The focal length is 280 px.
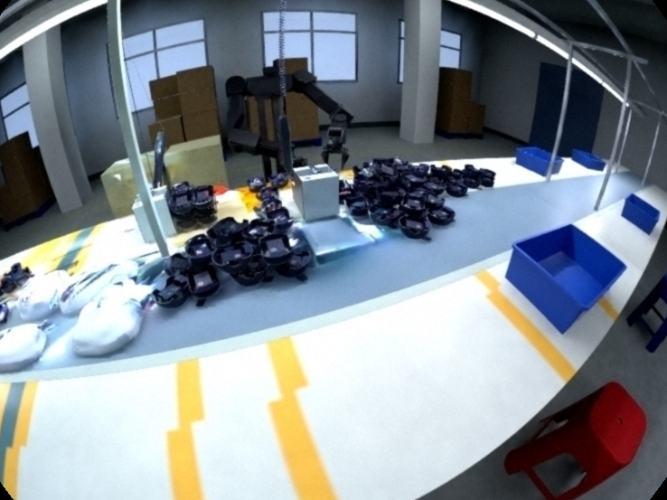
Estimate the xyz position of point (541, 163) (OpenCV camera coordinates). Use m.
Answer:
(1.340, -0.555, 1.388)

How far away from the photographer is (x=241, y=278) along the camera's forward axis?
25.23 inches

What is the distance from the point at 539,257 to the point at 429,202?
0.430 meters

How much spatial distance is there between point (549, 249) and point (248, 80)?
1628mm

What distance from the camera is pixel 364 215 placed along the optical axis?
36.88 inches

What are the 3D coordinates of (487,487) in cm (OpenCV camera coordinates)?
(59.0, 90.8, 67.5)

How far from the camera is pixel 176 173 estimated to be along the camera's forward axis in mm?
1996

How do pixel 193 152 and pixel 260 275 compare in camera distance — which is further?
pixel 193 152

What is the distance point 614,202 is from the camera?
119.9 cm

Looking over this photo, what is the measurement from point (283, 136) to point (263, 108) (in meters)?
0.865

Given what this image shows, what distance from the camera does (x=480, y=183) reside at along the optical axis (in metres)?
1.136

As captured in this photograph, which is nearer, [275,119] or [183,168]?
[275,119]

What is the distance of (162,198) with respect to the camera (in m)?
0.778

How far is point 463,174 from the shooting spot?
1.256 meters

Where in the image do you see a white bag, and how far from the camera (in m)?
(106, 331), 0.468 m

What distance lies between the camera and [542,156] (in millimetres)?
1636

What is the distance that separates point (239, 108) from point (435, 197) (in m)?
1.095

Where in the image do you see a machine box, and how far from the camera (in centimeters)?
[313, 180], 84.2 centimeters

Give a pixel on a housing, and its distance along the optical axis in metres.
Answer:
(201,284), 0.624 metres

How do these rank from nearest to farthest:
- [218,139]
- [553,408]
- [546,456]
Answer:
1. [546,456]
2. [553,408]
3. [218,139]
